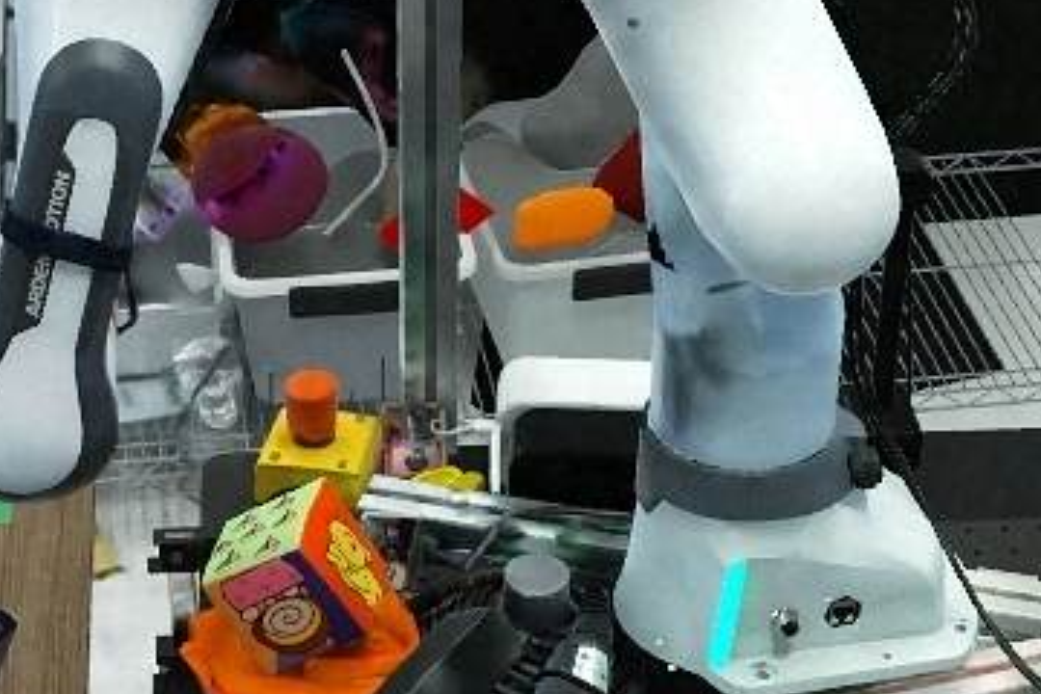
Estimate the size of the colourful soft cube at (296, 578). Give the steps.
Actual size ≈ 10.7 cm
Edges: (223, 615), (369, 542)
Size in pixels = √((369 − 223)² + (615 − 542)²) = 163 px
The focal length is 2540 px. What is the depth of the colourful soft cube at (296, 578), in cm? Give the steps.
Depth = focal length × actual size ÷ size in pixels = 2540 × 10.7 ÷ 163 = 166.7 cm
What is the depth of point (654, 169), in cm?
144.1
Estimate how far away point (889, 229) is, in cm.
131.7
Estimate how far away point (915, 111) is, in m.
1.380
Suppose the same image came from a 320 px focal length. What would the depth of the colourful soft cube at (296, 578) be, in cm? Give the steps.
Depth = focal length × actual size ÷ size in pixels = 320 × 10.7 ÷ 163 = 21.0 cm
